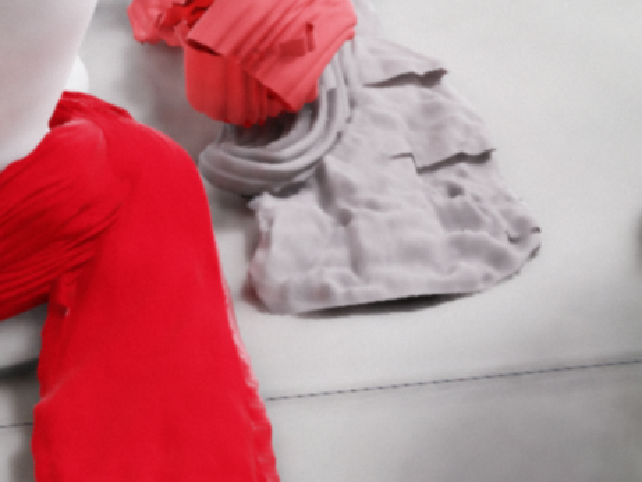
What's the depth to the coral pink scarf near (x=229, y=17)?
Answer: From where the picture was taken, the coral pink scarf near (x=229, y=17) is about 835mm away.
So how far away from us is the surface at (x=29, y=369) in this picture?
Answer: The range from the camera to the surface at (x=29, y=369) is 736mm.
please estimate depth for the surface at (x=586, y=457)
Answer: The depth at the surface at (x=586, y=457) is 656mm.
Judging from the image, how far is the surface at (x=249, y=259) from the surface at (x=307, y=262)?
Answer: The real-world distance between the surface at (x=249, y=259) and the surface at (x=307, y=262) is approximately 32mm.
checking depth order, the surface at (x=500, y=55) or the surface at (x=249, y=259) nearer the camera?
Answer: Between the surface at (x=500, y=55) and the surface at (x=249, y=259), the one closer to the camera is the surface at (x=249, y=259).
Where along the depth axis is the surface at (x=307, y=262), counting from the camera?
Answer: In this image, the depth of the surface at (x=307, y=262) is roughly 790mm.
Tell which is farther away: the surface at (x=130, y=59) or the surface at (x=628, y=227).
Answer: As for the surface at (x=130, y=59) and the surface at (x=628, y=227), the farther away is the surface at (x=130, y=59).
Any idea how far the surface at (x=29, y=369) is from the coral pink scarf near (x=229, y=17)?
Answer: The Euclidean distance from the surface at (x=29, y=369) to the coral pink scarf near (x=229, y=17) measures 195mm.
